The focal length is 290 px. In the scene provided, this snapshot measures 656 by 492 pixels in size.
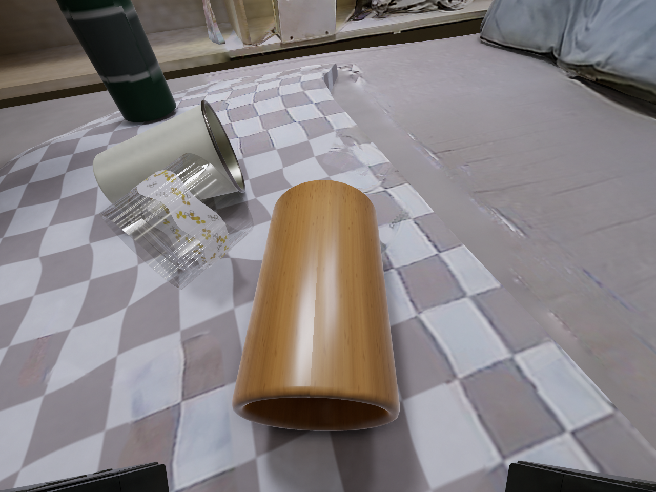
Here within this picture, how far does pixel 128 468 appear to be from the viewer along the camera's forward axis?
2.46 inches

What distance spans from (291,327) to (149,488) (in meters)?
0.060

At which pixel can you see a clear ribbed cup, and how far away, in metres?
(163, 233), 0.172 metres

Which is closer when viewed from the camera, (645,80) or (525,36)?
(645,80)

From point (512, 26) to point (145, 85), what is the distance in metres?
0.757

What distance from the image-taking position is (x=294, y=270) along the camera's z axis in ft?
0.439

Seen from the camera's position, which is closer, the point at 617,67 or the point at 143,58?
the point at 143,58

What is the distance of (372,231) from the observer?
6.58 inches

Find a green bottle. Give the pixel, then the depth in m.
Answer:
[123, 70], 0.350 m

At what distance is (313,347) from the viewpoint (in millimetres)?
109

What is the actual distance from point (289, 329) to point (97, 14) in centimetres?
41.0

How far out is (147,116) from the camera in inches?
15.42

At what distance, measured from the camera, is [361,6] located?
0.727 metres

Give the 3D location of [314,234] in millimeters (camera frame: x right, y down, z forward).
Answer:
(-7, -5, 146)

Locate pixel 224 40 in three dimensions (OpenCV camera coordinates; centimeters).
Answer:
(-23.6, -46.9, 66.9)

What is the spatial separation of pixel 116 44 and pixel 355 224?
1.238 ft

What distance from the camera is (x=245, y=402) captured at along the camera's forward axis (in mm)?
109

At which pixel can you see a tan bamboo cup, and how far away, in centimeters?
(331, 344), 11.0 centimeters

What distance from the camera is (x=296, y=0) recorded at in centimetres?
60.5
